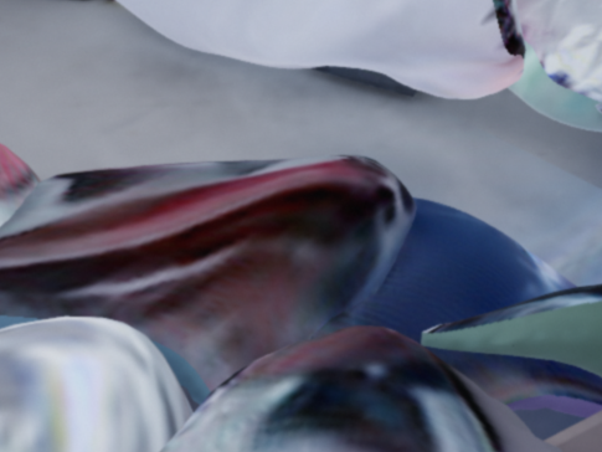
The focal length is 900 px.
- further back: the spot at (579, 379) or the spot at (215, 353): spot at (579, 379)
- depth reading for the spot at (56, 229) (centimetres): 38.1
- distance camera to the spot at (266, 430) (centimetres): 24.1
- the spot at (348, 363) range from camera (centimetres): 27.1
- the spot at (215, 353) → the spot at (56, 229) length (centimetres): 10.1
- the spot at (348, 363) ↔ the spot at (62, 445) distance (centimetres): 8.5
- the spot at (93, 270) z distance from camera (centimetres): 35.2
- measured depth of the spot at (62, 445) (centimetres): 24.6
